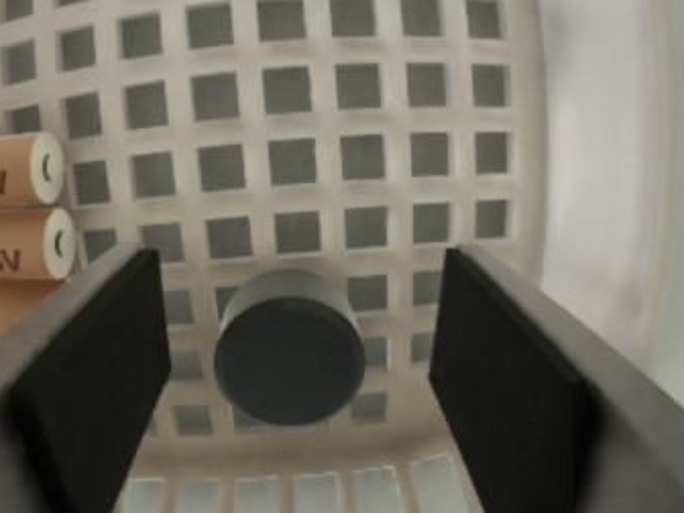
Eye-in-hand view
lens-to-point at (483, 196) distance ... 9.4 centimetres
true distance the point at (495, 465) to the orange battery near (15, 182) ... 8.8 centimetres
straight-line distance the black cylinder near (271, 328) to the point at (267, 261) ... 1.9 centimetres
